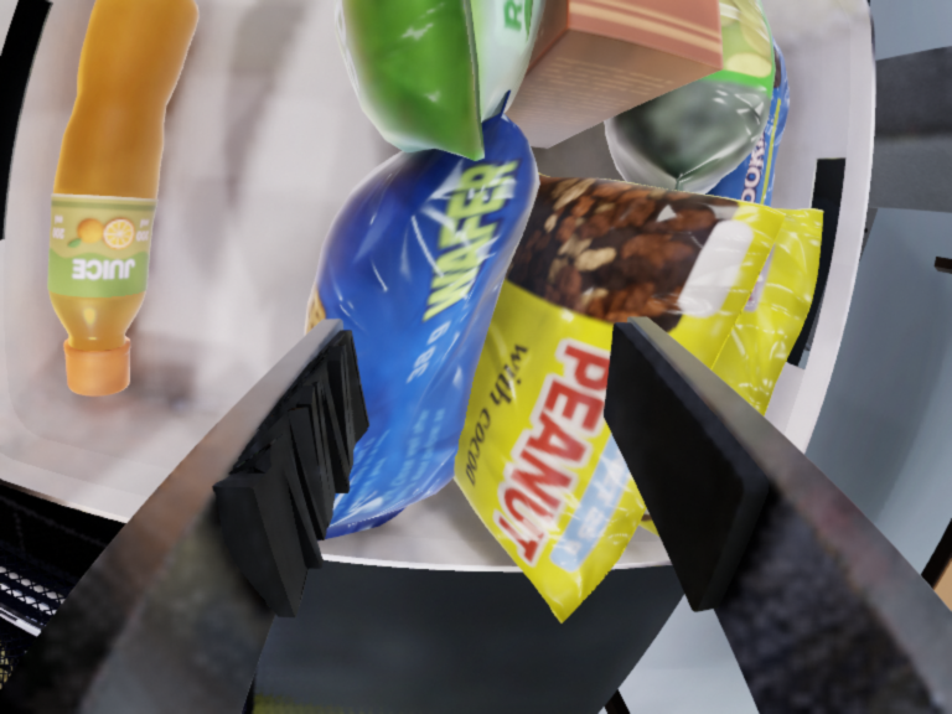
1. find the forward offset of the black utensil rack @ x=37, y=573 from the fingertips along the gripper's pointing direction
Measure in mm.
about 55 mm
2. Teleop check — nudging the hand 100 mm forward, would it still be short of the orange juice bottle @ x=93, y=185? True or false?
false
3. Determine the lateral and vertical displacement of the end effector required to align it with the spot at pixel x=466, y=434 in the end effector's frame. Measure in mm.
left: 4 mm / down: 38 mm
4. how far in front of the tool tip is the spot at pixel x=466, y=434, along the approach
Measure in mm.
about 40 mm
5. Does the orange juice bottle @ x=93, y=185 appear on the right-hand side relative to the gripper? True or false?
false
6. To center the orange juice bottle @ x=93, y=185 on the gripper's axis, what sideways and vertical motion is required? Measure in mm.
left: 136 mm / up: 44 mm
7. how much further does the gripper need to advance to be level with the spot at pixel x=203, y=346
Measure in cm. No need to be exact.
about 10 cm
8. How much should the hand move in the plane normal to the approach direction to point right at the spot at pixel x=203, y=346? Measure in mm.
left: 120 mm / down: 32 mm
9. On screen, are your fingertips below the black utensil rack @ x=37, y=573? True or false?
false
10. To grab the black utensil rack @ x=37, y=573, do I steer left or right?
left
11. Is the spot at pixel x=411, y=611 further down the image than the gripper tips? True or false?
true
